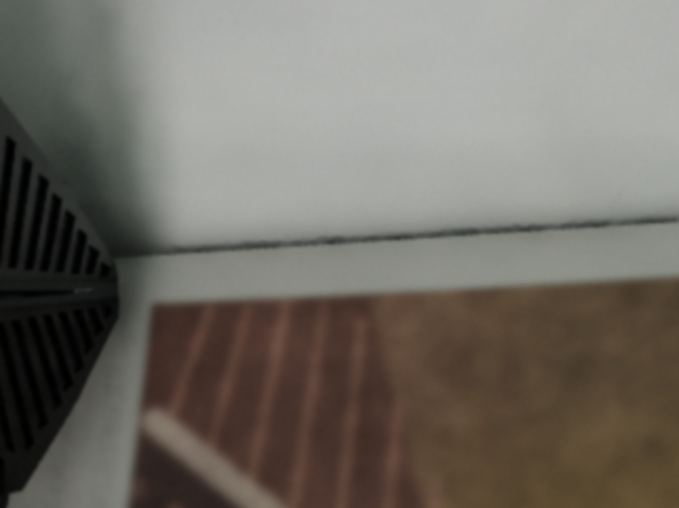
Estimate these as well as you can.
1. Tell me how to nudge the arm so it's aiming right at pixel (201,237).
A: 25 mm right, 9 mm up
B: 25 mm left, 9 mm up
A
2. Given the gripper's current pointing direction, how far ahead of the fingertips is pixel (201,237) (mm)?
8 mm
